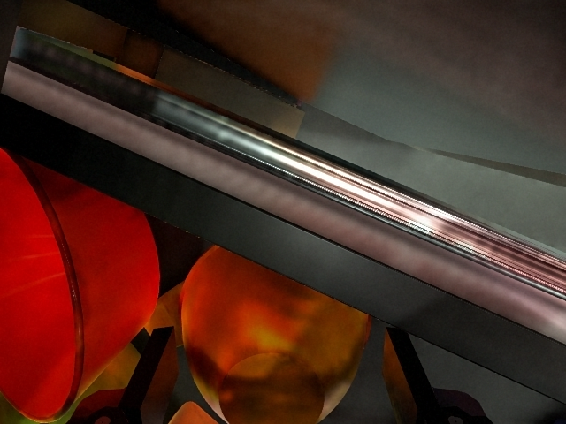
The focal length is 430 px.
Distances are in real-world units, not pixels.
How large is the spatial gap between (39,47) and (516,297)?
6.71 inches

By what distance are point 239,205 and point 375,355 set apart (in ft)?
0.361

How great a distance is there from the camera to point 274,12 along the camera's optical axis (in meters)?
0.075

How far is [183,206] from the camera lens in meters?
0.106

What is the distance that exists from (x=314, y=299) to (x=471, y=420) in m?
0.052

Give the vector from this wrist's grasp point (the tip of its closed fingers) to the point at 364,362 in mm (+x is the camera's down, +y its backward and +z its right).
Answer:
(18, -19, 35)

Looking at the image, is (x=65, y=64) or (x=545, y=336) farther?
(x=65, y=64)

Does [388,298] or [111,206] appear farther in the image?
[111,206]

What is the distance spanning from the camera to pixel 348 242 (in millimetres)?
106

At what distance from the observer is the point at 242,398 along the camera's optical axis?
0.125 metres

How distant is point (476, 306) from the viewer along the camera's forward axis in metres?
0.099

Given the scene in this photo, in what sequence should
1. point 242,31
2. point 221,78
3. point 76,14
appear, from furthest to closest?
point 221,78, point 76,14, point 242,31

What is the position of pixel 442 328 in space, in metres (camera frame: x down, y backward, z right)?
(0.027, -0.101, 0.037)

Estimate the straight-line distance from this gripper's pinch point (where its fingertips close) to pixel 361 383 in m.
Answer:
0.049

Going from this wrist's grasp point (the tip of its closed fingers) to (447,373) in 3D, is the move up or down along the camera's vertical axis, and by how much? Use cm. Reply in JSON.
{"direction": "down", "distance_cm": 2.0}

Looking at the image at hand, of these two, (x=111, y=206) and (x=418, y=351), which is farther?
(x=418, y=351)

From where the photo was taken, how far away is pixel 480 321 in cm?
9.9

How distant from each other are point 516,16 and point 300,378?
0.110m

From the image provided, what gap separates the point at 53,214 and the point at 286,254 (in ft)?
0.193

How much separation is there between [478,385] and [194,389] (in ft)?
0.403

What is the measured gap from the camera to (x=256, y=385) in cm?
12.3

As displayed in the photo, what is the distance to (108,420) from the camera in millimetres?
108

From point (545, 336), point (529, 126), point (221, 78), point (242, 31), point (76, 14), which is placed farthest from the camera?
point (221, 78)

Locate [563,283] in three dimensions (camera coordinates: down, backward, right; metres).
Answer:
(0.022, -0.131, 0.085)

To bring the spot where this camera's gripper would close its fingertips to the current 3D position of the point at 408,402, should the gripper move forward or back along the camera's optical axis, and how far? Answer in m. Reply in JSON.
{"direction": "back", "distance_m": 0.038}

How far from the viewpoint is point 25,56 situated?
14.7 centimetres

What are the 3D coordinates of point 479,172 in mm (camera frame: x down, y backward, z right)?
(-76, -834, 381)
